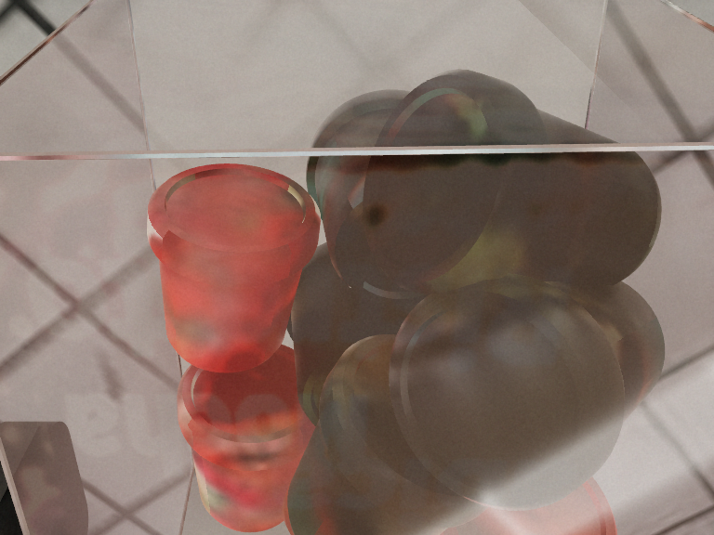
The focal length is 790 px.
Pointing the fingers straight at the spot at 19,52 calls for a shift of 2.5 inches left and 1.5 inches up.
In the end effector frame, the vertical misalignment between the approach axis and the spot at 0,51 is 1.5 inches up.
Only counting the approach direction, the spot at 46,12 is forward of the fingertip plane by 2.1 inches.
